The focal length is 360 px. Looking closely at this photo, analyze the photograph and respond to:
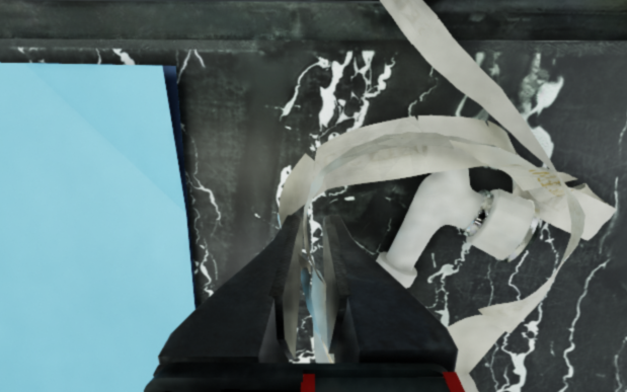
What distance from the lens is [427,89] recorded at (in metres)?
0.22

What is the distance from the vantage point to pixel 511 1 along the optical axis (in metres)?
0.21

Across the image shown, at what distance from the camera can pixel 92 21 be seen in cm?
22.2

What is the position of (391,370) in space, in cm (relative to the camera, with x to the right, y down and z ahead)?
(1.5, 3.5, 7.2)

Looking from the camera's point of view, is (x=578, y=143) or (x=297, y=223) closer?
(x=297, y=223)

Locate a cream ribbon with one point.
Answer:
(444, 149)

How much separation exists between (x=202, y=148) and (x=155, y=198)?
4.4 cm

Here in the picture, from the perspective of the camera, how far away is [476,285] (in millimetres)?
257

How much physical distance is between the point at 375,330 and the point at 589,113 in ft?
0.73

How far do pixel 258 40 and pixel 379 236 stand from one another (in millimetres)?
149

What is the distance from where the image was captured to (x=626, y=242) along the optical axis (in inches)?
9.67

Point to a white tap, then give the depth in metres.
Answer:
(493, 220), 0.202 metres

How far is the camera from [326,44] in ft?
0.70

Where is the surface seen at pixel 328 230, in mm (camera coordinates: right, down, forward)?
(6, 13, 133)

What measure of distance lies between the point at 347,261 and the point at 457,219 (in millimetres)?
127

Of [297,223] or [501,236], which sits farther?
[501,236]

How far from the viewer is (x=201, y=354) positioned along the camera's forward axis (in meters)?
0.07

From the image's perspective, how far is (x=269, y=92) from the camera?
22.2 centimetres

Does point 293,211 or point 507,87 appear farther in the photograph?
point 507,87
